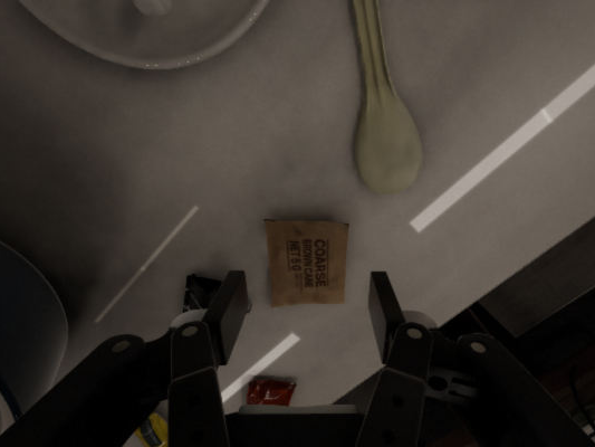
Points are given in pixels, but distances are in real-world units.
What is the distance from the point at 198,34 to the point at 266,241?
0.349 ft

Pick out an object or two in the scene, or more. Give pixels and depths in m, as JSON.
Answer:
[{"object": "brown paper packet", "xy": [306, 269], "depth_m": 0.177}, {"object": "plastic spoon", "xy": [400, 161], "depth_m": 0.145}]

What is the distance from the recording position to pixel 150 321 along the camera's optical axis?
0.204 metres

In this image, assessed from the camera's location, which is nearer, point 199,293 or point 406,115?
point 406,115

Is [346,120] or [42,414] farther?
[346,120]

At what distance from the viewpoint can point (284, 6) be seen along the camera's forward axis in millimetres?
132

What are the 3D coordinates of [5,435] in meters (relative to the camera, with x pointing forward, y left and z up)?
(0.072, 0.066, -0.048)

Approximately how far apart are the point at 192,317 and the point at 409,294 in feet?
0.441

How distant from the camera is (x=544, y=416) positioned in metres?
0.066

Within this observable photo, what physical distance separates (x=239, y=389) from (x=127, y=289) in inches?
4.31

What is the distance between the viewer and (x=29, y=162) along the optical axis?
0.547 ft

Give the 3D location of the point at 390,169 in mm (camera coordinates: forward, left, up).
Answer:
(147, -48, 28)

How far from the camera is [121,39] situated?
12.8cm

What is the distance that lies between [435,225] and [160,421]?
0.812 ft

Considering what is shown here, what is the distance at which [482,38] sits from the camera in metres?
0.131

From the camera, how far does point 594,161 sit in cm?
14.8

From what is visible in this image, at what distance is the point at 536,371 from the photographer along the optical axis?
1142mm

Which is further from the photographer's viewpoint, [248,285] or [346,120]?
[248,285]
